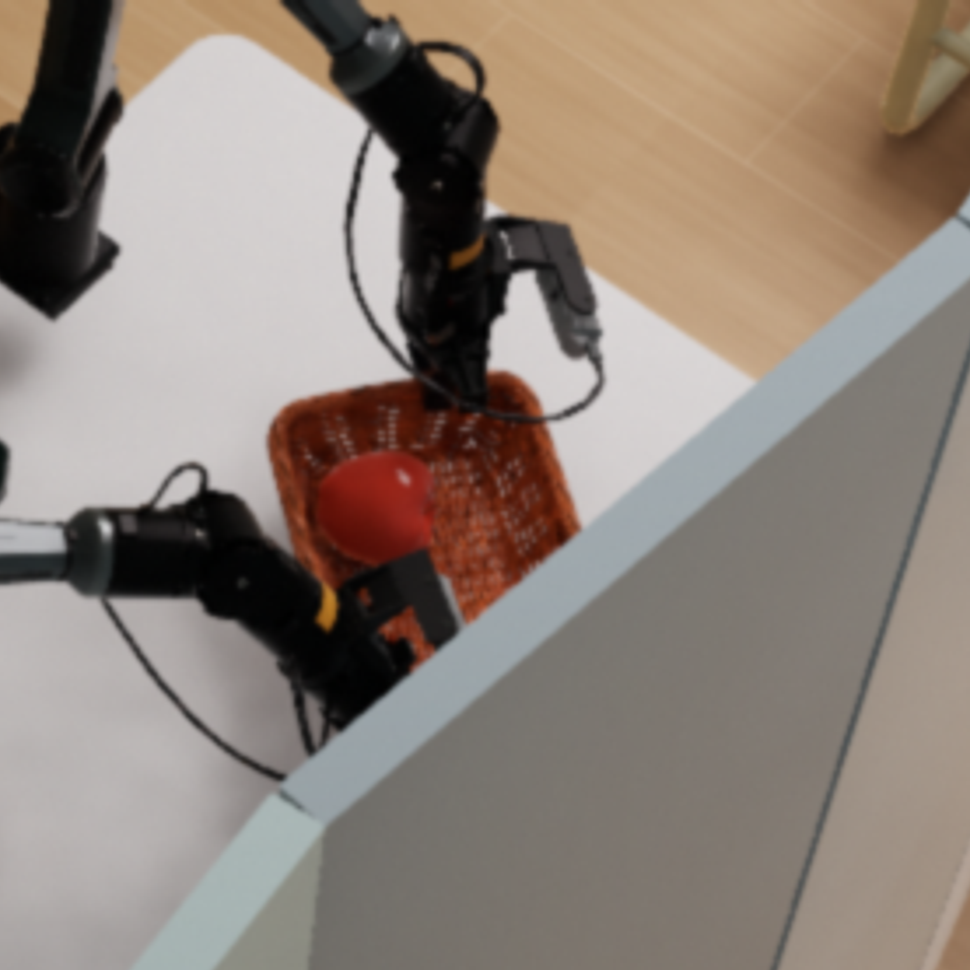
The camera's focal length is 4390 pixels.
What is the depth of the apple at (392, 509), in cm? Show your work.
True size ≈ 8.2 cm
Endpoints: (318, 509), (436, 509)
Size in the image = 436 - 318 = 118 px
Distance from the camera = focal length · true size / size in the image = 4390 · 8.2 / 118 = 305.1 cm
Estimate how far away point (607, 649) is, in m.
1.774
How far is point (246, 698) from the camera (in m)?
3.025
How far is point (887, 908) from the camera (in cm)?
271.5
